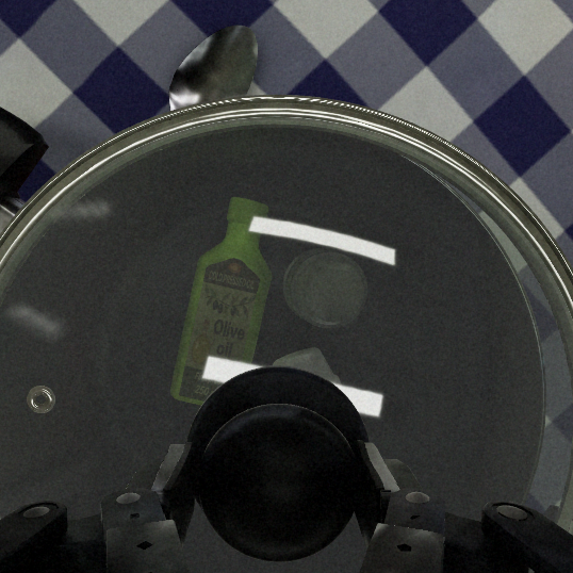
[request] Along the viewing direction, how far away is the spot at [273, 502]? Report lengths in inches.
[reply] 5 inches
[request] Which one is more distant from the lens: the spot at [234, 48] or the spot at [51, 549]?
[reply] The spot at [234, 48]
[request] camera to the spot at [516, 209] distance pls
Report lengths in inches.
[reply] 7 inches
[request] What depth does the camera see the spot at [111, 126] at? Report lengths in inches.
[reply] 13 inches
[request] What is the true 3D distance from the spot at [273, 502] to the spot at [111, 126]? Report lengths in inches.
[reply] 10 inches
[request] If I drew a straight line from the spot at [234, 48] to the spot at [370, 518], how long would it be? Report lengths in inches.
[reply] 10 inches
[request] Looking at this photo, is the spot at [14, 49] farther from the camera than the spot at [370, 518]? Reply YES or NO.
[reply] YES
